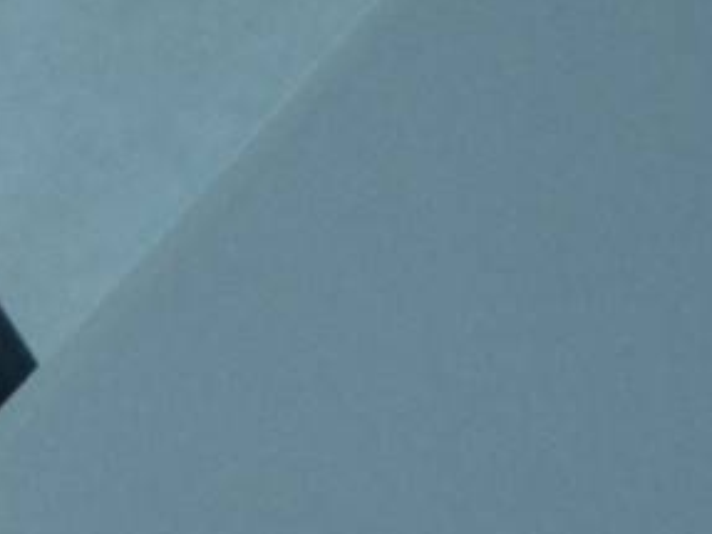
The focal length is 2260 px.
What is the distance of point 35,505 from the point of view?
0.20 metres

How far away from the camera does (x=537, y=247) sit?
0.22 meters

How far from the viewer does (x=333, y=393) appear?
0.21 m

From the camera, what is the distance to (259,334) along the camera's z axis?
210 mm

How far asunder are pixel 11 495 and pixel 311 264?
0.04 m

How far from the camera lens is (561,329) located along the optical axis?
0.21m

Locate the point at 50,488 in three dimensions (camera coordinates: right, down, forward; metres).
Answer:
(-0.027, 0.020, 0.199)

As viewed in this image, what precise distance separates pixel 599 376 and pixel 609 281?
0.01 m

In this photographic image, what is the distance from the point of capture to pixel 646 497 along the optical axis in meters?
0.20

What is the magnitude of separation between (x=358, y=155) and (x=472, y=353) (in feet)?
0.08

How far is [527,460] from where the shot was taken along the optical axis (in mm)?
205

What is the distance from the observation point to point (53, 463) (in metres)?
0.20

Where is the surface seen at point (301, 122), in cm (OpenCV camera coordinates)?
(-0.5, -1.4, 22.4)

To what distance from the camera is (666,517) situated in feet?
0.66

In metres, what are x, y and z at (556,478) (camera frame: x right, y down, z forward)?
(0.018, 0.019, 0.204)

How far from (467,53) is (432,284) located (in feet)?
0.09
